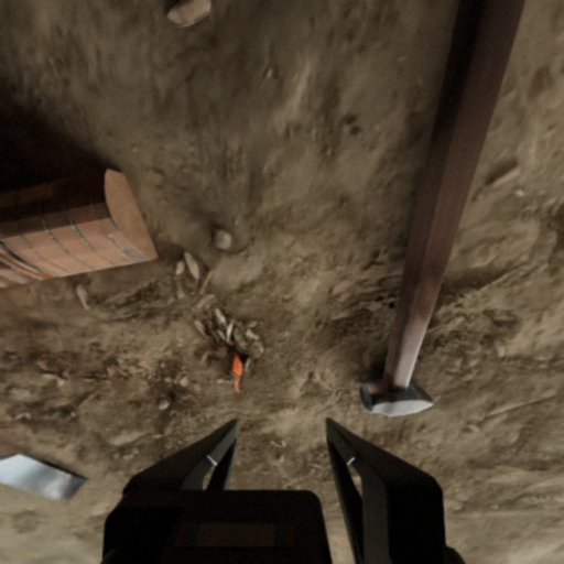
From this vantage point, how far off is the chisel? 0.254 metres
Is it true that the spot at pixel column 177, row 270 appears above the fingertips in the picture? yes
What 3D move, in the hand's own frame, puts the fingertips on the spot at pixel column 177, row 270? left 0.100 metres, up 0.126 metres, forward 0.026 metres
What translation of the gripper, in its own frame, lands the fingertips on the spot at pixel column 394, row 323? right 0.114 metres, up 0.074 metres, forward 0.039 metres
